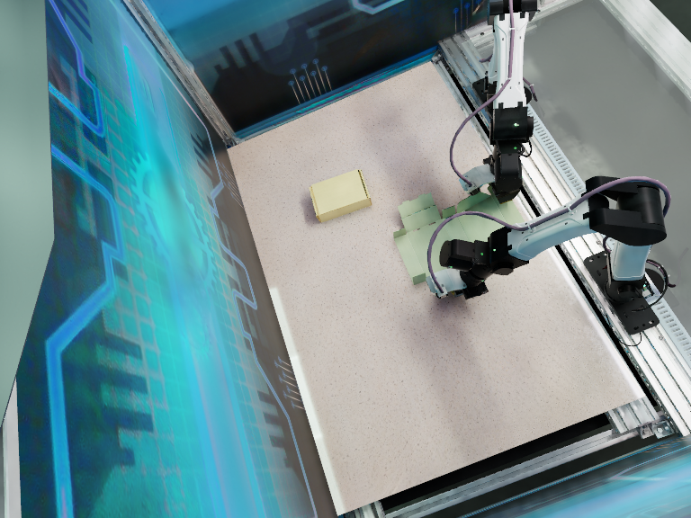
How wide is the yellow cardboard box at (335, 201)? approx. 0.16 metres
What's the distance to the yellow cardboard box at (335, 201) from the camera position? approx. 1.36 metres
